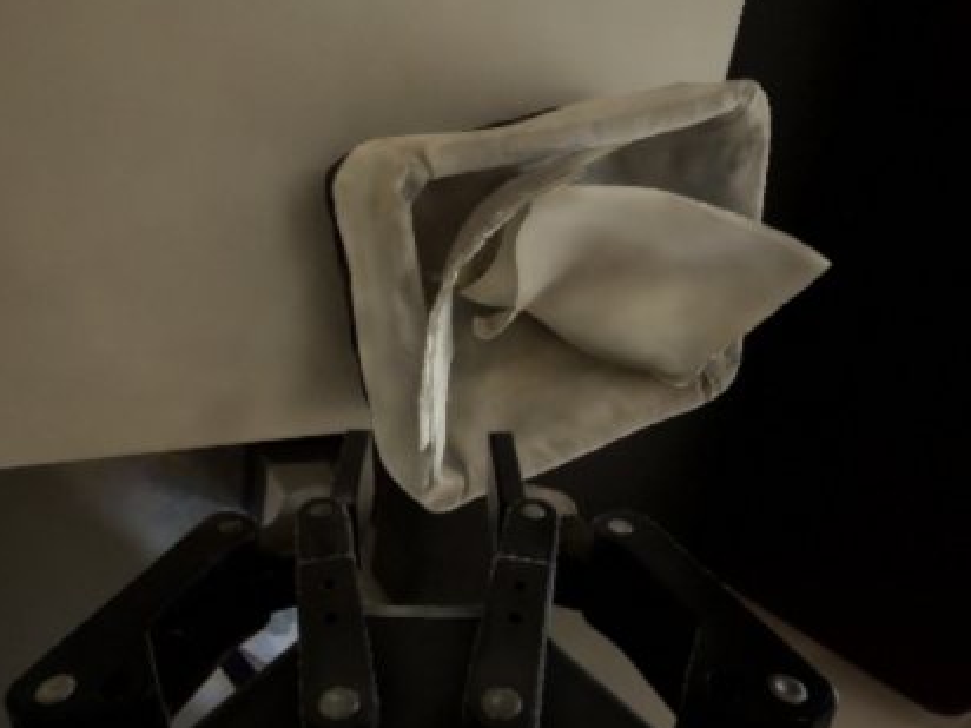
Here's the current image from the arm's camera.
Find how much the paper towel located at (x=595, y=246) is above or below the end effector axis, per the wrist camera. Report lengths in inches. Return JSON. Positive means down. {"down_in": -1.3}
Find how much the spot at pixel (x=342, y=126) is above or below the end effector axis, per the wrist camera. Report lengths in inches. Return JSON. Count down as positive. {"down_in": -3.0}
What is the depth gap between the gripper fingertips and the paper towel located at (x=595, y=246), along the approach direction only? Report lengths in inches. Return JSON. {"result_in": 4.6}
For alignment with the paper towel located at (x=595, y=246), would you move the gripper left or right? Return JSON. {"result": "right"}
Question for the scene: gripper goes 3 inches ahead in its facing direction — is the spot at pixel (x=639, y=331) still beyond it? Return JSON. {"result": true}
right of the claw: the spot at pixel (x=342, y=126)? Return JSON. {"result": false}
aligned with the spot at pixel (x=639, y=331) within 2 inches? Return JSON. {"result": false}
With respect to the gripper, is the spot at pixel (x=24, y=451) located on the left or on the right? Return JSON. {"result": "left"}
